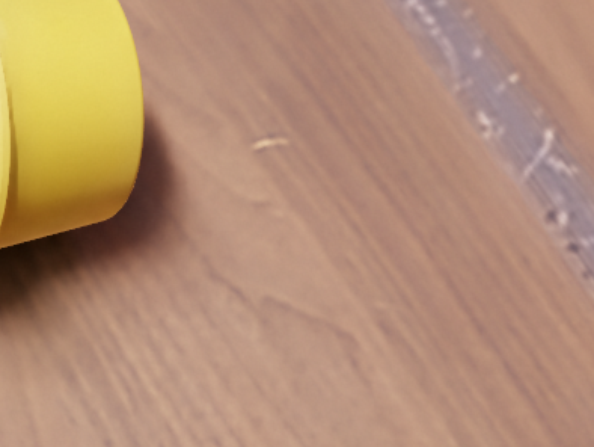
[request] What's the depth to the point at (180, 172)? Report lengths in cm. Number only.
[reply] 91.4
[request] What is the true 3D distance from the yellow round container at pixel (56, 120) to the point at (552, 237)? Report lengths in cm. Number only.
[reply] 15.4
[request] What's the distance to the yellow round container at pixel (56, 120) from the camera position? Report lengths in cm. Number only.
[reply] 83.9
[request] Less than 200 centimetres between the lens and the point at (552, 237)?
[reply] yes
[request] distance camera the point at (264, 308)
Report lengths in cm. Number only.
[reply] 89.4
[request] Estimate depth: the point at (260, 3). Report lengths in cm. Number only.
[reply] 94.8
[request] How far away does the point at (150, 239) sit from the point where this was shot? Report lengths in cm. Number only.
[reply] 90.1
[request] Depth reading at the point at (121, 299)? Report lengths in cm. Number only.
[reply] 89.0
